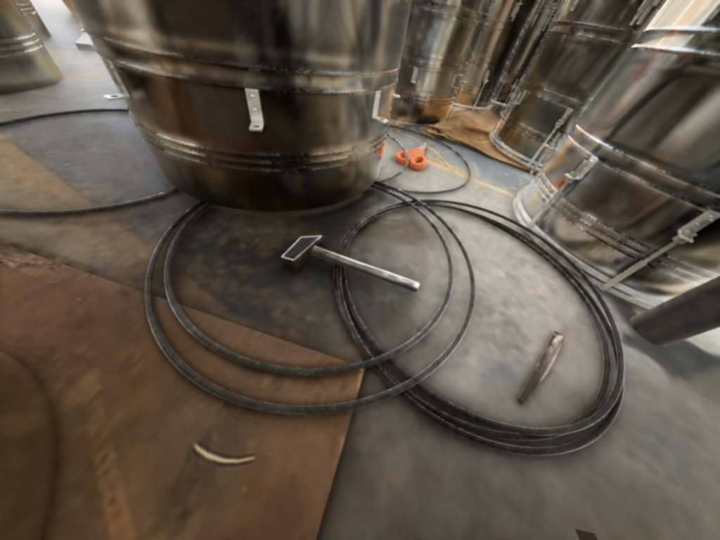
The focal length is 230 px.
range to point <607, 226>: 36.8 cm
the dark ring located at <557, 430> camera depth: 23.1 cm
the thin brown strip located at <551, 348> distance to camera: 30.4 cm
